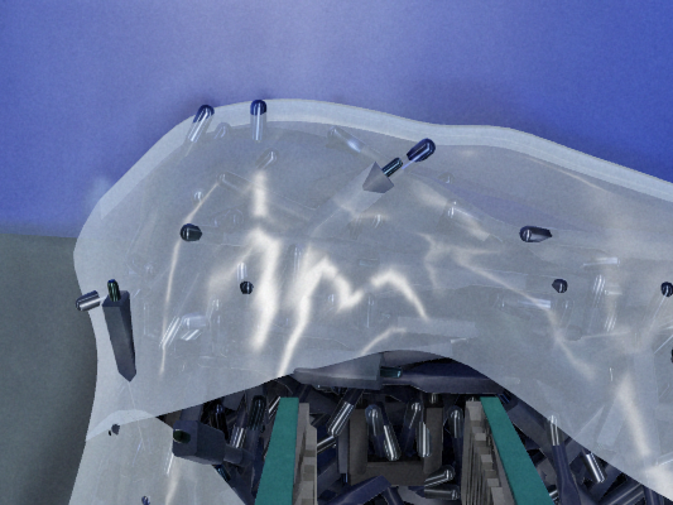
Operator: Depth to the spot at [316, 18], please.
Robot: roughly 21.5 cm
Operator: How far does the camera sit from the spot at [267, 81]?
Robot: roughly 22.0 cm
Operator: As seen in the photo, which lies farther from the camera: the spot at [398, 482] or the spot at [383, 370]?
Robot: the spot at [398, 482]
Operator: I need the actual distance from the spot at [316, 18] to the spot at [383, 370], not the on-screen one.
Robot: roughly 8.2 cm
